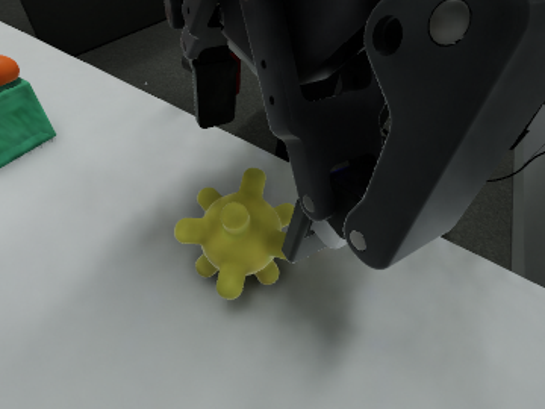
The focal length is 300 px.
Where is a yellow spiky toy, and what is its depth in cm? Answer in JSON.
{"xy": [232, 238], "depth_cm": 16.2}
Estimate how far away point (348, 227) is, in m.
0.07
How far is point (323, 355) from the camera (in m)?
0.17
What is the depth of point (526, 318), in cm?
20.3
